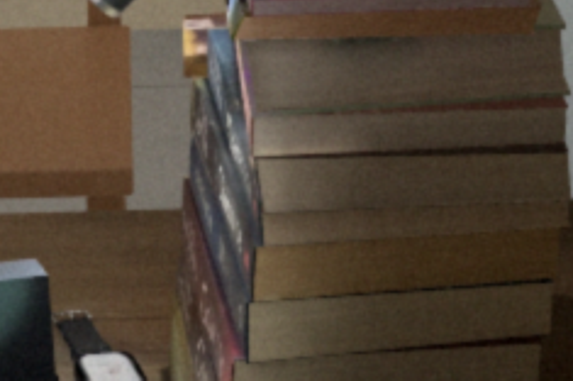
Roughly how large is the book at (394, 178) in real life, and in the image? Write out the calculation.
Actual size ≈ 15.7 cm
Edges: (256, 184), (567, 172)
Apparent size = √((567 - 256)² + (184 - 172)²) = 311 px
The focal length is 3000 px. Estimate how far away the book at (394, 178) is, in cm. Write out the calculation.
Depth = focal length · actual size / apparent size = 3000 · 15.7 / 311 = 151.4 cm
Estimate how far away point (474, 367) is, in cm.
155.4
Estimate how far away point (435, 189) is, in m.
1.510
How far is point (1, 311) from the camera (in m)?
1.548
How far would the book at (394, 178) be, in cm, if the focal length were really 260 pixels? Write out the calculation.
Depth = focal length · actual size / apparent size = 260 · 15.7 / 311 = 13.1 cm
